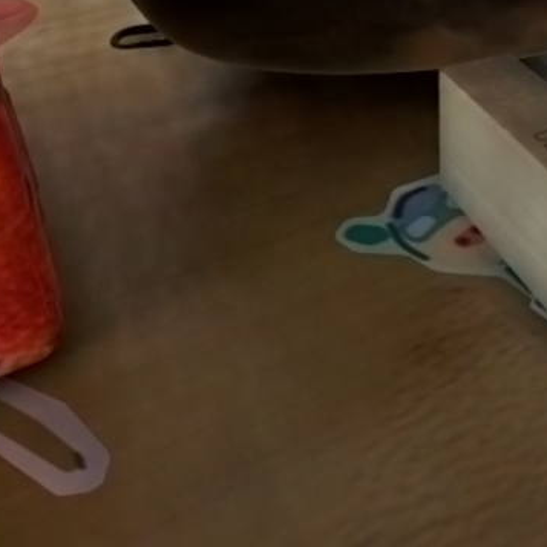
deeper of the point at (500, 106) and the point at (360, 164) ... point at (360, 164)
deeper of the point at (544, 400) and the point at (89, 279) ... point at (89, 279)
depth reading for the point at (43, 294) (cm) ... 13.4
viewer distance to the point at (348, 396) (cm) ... 12.8
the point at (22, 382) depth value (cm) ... 13.9
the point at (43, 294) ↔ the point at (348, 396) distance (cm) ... 4.8
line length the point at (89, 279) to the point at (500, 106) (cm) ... 7.8
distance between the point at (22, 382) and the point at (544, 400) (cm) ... 7.8
